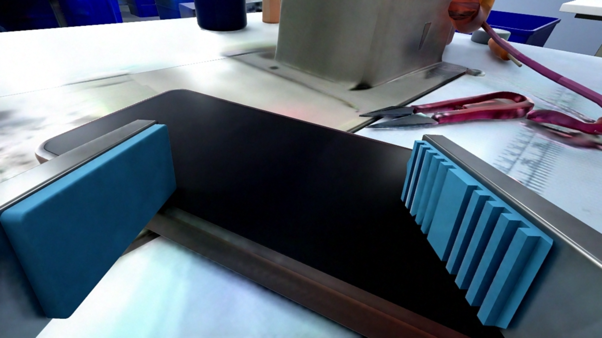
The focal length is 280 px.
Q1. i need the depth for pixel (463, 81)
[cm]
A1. 24.5 cm

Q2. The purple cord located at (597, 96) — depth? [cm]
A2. 17.2 cm

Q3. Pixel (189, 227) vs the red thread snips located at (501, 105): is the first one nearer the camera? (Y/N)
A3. Y

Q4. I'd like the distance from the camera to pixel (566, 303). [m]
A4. 0.038 m

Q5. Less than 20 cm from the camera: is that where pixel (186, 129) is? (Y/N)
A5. Y

